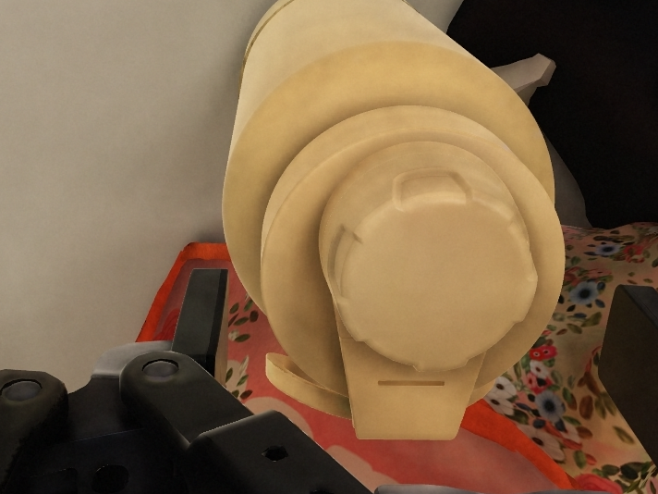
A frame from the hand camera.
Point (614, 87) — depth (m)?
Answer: Close to 0.348 metres.
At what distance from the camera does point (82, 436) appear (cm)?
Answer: 11.2 centimetres or so.
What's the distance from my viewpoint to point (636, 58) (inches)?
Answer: Somewhere near 13.8 inches.
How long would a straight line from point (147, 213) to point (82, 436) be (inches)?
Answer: They're about 12.6 inches apart.
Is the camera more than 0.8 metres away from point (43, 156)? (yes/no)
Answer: No
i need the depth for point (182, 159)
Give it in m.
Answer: Its depth is about 0.413 metres.
